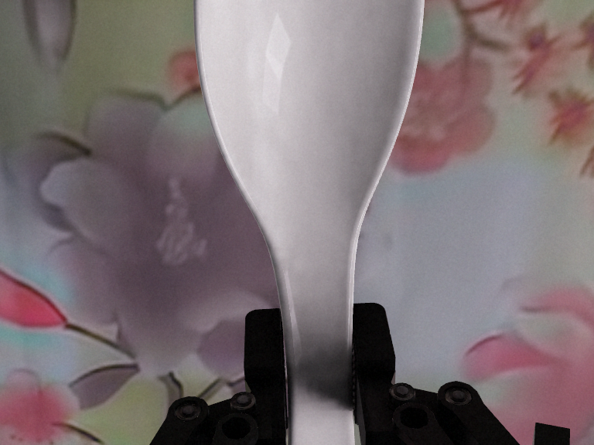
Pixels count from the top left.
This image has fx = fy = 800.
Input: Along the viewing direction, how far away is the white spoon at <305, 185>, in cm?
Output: 15.1cm.
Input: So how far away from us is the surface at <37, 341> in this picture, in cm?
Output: 21.1cm.
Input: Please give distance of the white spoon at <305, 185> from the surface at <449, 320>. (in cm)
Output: 8.1cm.
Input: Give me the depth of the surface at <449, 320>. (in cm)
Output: 21.4cm.
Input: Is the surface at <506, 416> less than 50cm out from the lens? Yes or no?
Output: Yes.
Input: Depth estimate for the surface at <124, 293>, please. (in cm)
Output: 20.8cm.
